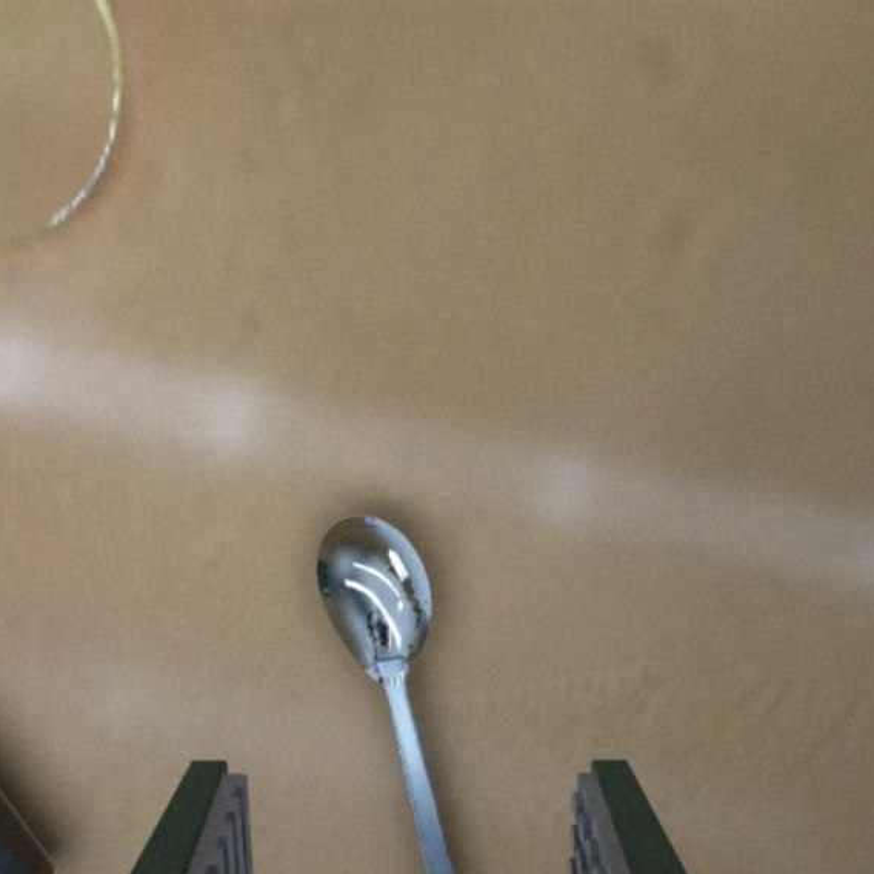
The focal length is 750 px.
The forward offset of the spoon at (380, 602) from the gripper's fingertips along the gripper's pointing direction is 8.6 centimeters.
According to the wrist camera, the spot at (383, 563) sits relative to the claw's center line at 0.4 centimeters up.
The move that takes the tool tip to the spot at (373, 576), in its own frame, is 0.9 centimeters left, 0.0 centimeters up and 8.6 centimeters forward.
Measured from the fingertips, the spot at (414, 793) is 10.0 centimeters away.
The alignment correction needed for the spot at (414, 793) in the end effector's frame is 0.1 centimeters right and 5.8 centimeters down.
